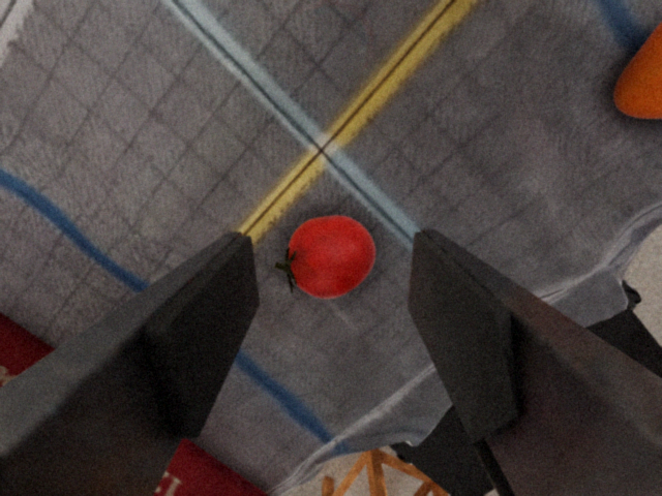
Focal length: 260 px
Prompt: gripper cam: up or down to line up with point [171, 88]? Answer in a sentence.
Response: Per the wrist feed, pointing the jaws at point [171, 88] needs a move up.

Prompt: Which horizontal and vertical shift centers the end effector on the red tomato at [341, 246]? Answer in a sentence.
Response: Lining up the fingers on the red tomato at [341, 246] means moving them 0.3 cm to the right and 0.4 cm up.

Prompt: In the hand cam, gripper up or down to aim squarely at point [365, 205]? Answer in a sentence.
Response: To line up on point [365, 205], the camera view shows the gripper should go up.

Prompt: Give me the in-plane correction for aiming the gripper at point [345, 283]. Answer in a sentence.
Response: Lining the jaws up with point [345, 283] requires a translation of 0.5 cm to the right and 0.8 cm down.

Prompt: Find the distance between the red tomato at [341, 246] and the camera. Answer in a sentence.
Response: The red tomato at [341, 246] is at a depth of 8.4 cm.

